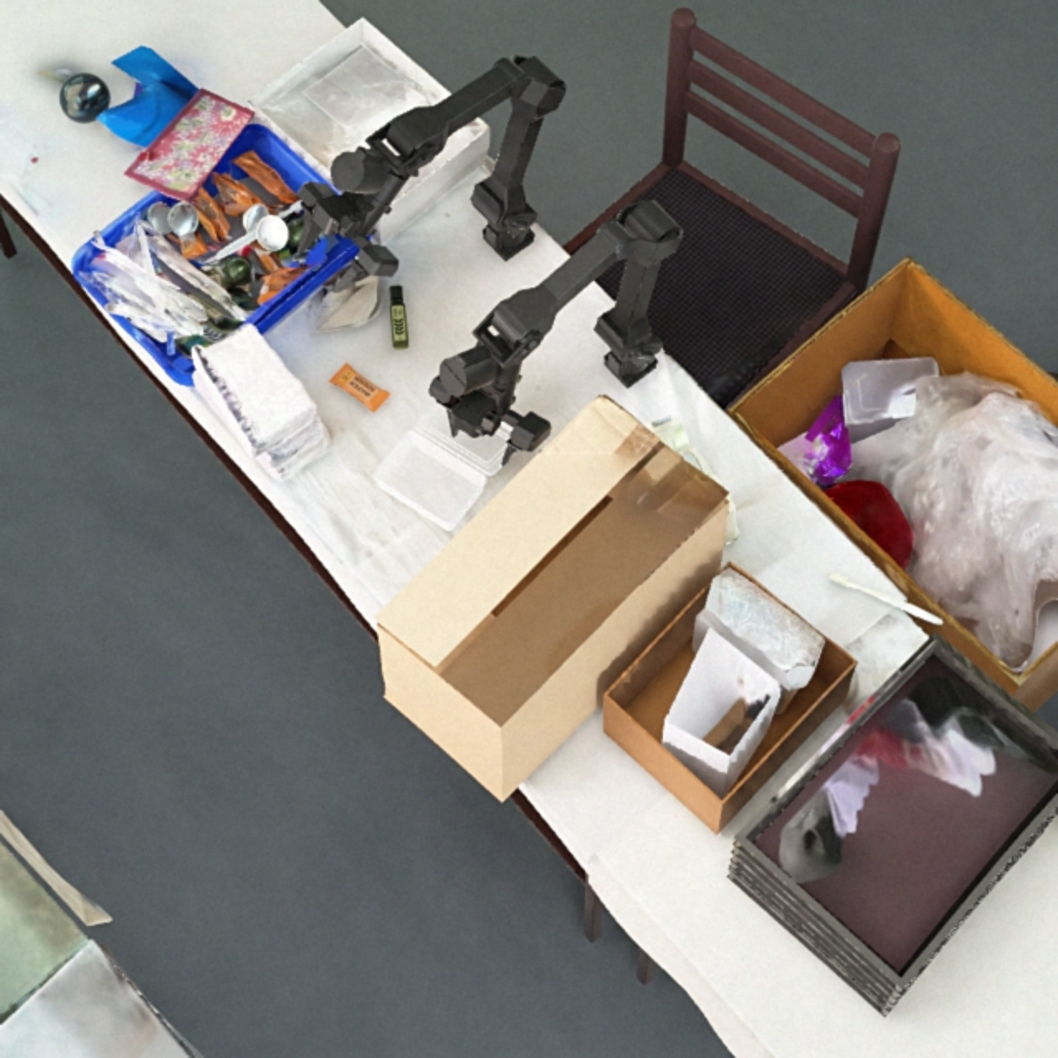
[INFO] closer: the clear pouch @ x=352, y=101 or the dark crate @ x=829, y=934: the dark crate
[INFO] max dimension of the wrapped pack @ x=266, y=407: 0.2 m
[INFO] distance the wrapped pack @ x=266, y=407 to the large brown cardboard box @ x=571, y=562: 0.6 m
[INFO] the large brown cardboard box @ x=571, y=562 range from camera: 3.1 m
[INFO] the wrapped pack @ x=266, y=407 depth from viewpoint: 3.4 m
